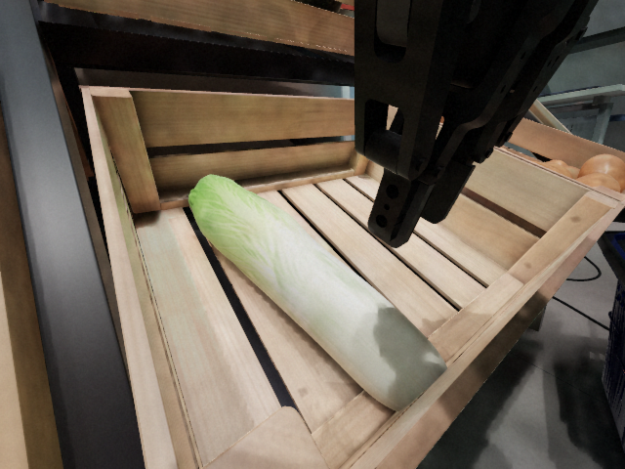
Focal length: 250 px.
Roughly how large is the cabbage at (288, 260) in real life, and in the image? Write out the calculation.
Real size ≈ 28.0 cm
Edges: (202, 178), (424, 390)
Size in pixels = √((424 - 202)² + (390 - 178)²) = 307 px
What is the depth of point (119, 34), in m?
0.261
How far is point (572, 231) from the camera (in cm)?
28.0
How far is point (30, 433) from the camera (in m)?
0.099
